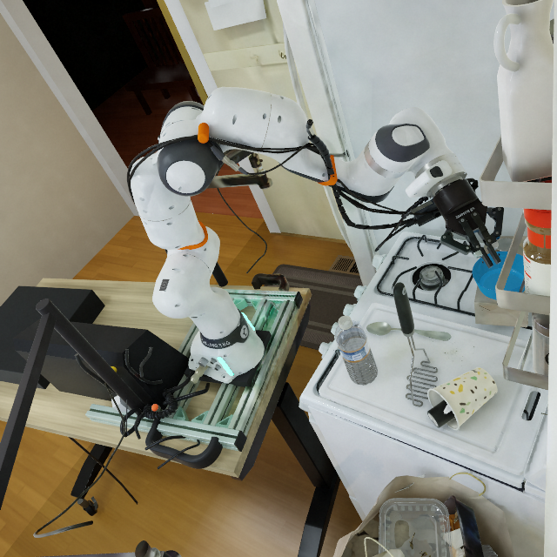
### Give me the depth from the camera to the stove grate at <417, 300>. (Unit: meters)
Maybe 1.33m.

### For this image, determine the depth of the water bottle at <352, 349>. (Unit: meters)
1.06m or so.

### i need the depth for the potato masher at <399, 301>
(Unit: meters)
It's roughly 0.92m from the lens.

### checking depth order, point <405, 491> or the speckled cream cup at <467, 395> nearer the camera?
It looks like the speckled cream cup at <467, 395> is nearer.

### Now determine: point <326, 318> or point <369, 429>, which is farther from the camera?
Point <326, 318> is the more distant one.

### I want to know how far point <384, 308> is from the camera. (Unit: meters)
Around 1.29m.

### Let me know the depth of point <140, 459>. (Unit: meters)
Approximately 2.43m.

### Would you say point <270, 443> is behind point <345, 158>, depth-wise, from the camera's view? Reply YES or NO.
YES

